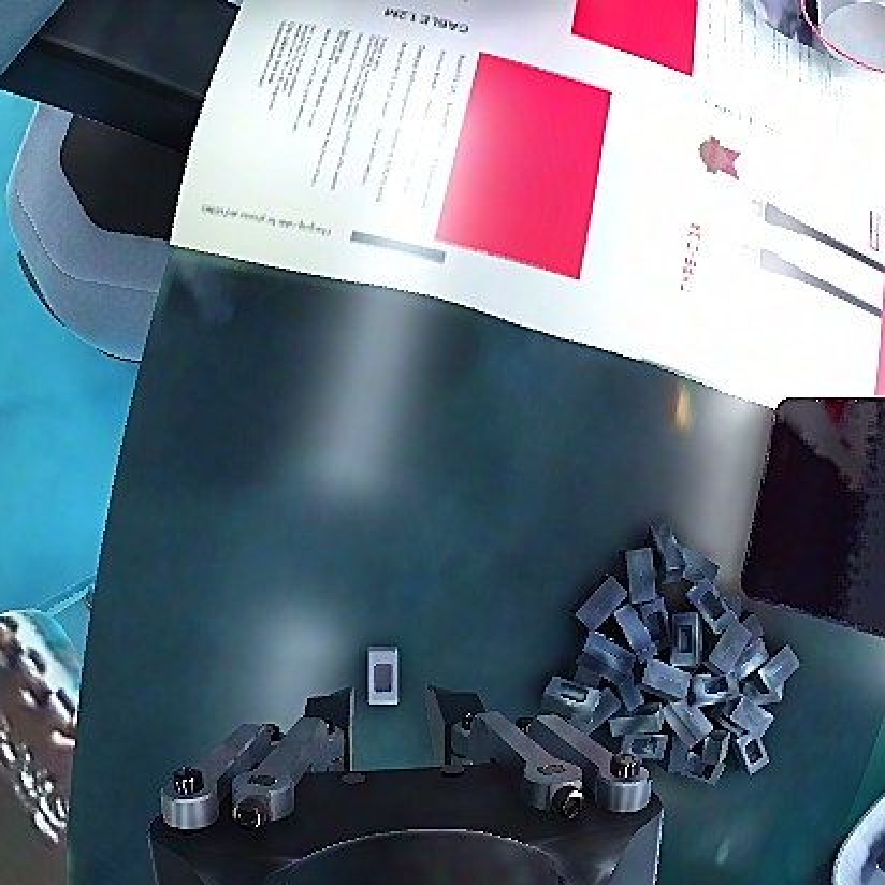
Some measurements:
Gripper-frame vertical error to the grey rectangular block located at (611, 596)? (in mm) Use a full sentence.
For the arm to point straight at the grey rectangular block located at (611, 596), its up/down shift in the gripper frame is 30mm up.
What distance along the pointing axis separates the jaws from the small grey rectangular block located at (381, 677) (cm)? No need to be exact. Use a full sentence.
The gripper's remaining advance to be level with the small grey rectangular block located at (381, 677) is 2cm.
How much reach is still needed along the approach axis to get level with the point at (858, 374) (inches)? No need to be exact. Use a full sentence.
Only counting the approach direction, the point at (858, 374) is forward of the fingertip plane by 1in.
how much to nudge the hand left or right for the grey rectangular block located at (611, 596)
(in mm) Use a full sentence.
The left-right offset of the grey rectangular block located at (611, 596) with respect to the end effector is 81mm right.
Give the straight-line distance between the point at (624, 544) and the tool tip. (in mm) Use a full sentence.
The Euclidean distance from the gripper fingertips to the point at (624, 544) is 103mm.
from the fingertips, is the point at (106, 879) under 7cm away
No
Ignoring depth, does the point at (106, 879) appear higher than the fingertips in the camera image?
No.
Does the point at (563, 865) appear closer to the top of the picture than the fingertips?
No.
